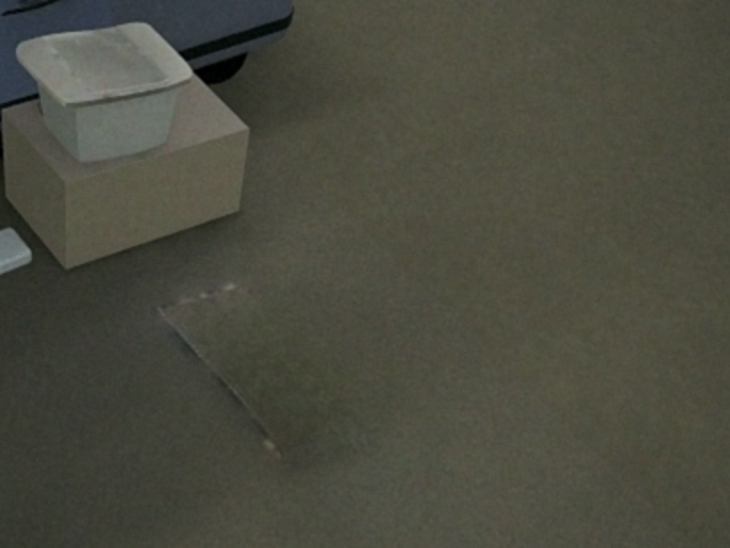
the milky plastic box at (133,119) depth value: 1.77 meters
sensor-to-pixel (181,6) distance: 1.99 meters
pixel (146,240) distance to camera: 1.96 meters
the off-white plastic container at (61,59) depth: 1.74 meters
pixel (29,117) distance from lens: 1.85 meters
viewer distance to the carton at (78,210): 1.82 meters
